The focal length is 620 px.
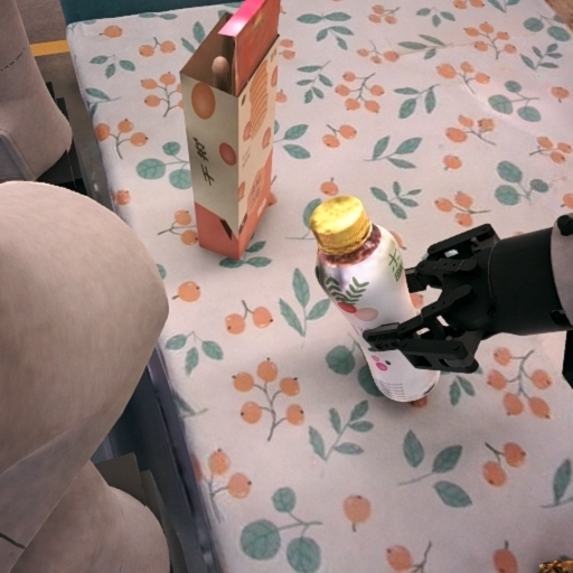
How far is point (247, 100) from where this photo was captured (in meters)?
0.519

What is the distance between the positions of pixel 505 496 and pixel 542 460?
0.055 metres

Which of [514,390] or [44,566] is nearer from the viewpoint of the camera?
[44,566]

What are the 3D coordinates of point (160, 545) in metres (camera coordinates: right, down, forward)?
(-0.104, 0.214, 0.516)

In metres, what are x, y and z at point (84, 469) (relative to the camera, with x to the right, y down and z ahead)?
(-0.112, 0.101, 0.346)

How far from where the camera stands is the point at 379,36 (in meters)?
0.914

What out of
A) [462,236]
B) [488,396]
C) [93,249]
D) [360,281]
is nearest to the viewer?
[93,249]

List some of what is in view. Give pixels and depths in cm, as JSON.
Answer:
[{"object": "biscuit box", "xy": [219, 115], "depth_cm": 52.1}, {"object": "wooden stick", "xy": [222, 80], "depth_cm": 51.2}, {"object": "white bottle", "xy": [383, 297], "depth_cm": 49.7}]

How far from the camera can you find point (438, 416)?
618mm

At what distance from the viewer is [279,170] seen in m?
0.766

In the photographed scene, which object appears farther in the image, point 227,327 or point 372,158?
point 372,158

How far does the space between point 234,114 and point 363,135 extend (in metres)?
0.333

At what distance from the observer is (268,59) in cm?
53.3

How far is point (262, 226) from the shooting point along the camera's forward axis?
2.365ft

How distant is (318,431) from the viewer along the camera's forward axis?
60.1cm

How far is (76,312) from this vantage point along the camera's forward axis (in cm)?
19.6

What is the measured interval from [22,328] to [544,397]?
597 millimetres

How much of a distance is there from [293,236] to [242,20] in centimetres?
29.0
